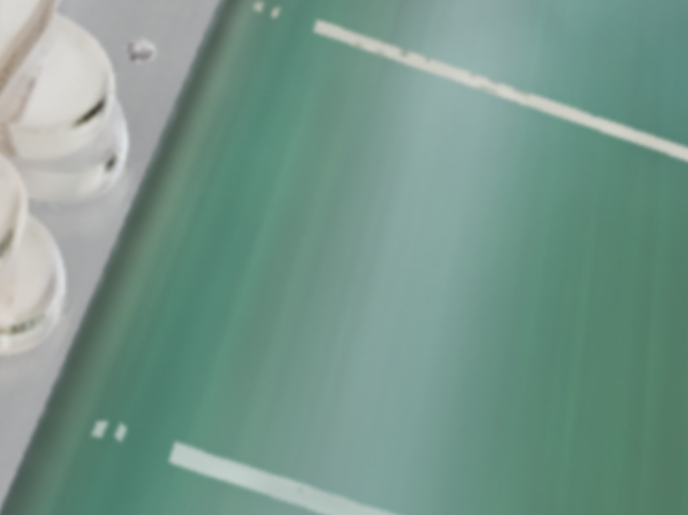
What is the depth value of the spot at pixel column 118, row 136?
approx. 55.3 cm
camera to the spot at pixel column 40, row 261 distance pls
approx. 50.8 cm
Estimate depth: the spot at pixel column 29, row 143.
approx. 51.9 cm
